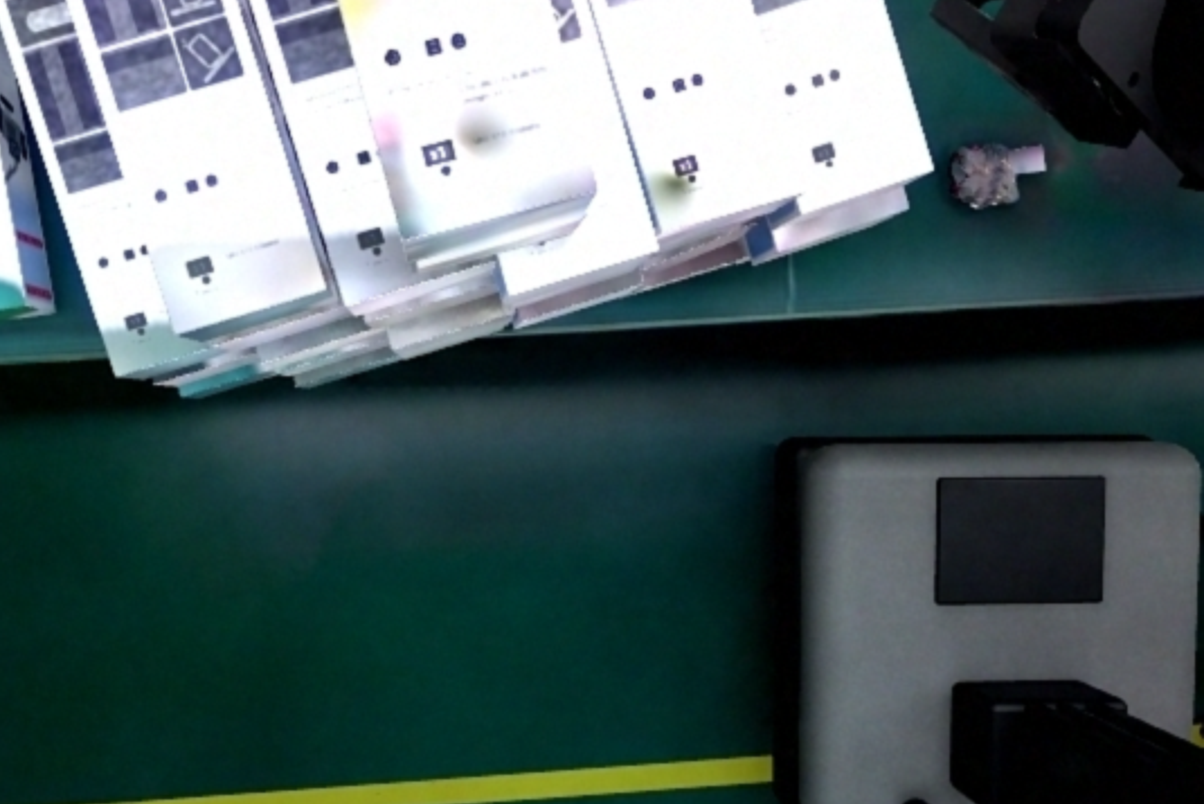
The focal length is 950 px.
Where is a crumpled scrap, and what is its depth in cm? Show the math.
Pixel: (968, 174)
Edges: (949, 179), (1044, 168)
Span in the image = √((1044 − 949)² + (179 − 168)²) = 96 px
Real span ≈ 6.2 cm
Depth = focal length × real span / span in the image = 950 × 6.2 / 96 = 61.4 cm
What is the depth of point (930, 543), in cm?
111.1
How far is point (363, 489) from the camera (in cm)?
129.1
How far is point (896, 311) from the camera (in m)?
0.596
